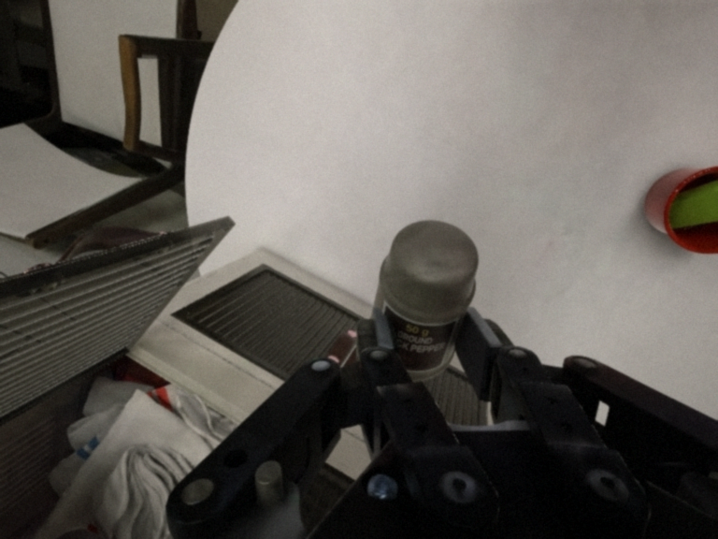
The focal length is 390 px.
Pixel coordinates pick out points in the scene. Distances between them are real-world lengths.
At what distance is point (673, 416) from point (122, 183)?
3.829ft

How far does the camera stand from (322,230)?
63.0cm

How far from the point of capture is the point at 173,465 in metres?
0.37

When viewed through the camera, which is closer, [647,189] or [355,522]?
[355,522]

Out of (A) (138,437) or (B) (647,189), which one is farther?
(B) (647,189)

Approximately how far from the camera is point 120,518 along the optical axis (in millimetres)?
354

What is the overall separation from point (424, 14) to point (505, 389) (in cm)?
53.2

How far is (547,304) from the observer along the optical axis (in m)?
0.56

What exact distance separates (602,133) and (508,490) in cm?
53.2

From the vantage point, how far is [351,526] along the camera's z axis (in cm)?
6.8

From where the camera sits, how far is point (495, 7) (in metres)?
0.47

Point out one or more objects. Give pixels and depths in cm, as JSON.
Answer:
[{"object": "toy pepper shaker", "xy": [436, 252], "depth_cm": 13.4}]

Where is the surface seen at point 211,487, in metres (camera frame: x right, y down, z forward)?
(-0.028, 0.041, 0.074)

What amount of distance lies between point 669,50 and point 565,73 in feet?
0.35

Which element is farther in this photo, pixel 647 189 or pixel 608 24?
pixel 647 189

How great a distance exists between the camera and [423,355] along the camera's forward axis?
160 mm

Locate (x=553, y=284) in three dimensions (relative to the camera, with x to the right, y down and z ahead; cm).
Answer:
(27.6, 2.1, 54.9)

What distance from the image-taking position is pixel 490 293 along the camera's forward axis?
0.58 meters
